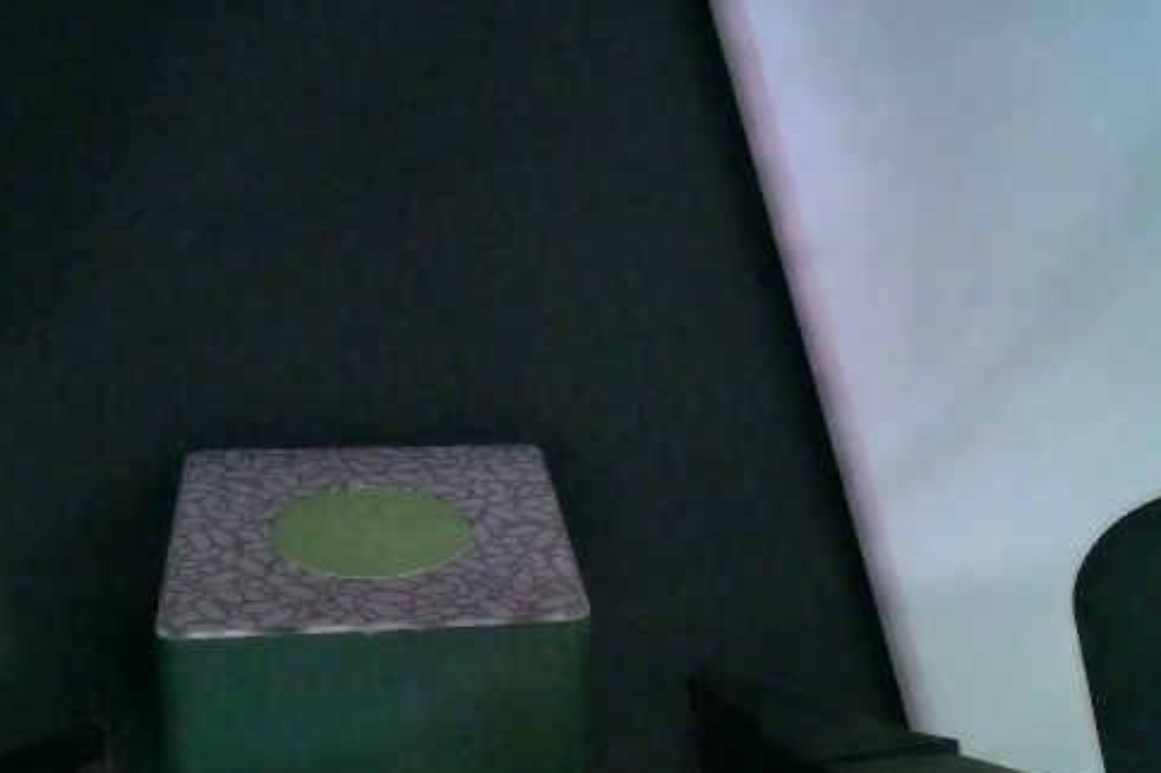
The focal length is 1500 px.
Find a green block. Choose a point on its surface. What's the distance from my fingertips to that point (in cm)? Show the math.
Where the fingertips would meet: at (403, 724), depth ≈ 14.9 cm
Green block: at (341, 586), depth ≈ 13.0 cm
Ahead = object depth − fingertip depth = 13.0 − 14.9 = -1.9 cm
Right of the fingertips ≈ -0.5 cm
Down from the fingertips ≈ -1.5 cm
Straight-line distance = √(ahead² + right² + down²) = √((-1.9)² + (-0.5)² + (-1.5)²) = 2.5 cm
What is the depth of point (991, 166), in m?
0.14
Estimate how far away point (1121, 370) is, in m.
0.15
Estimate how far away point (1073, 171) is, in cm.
14.5
